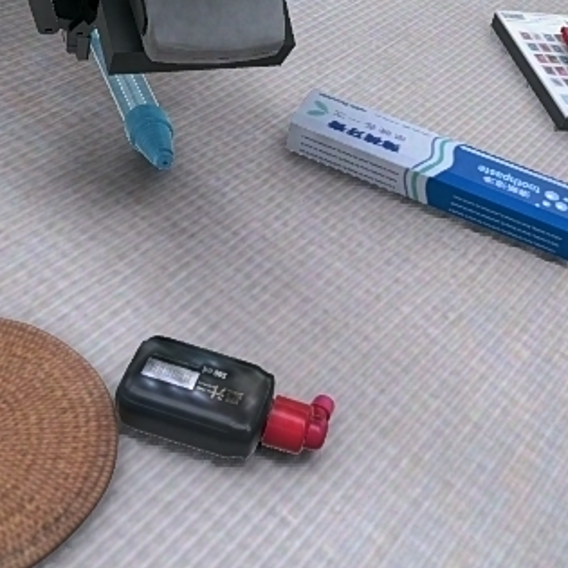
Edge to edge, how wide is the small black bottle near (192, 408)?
5.1 centimeters
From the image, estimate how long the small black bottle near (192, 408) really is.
7.6 centimeters
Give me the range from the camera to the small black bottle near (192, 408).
36.9 centimeters
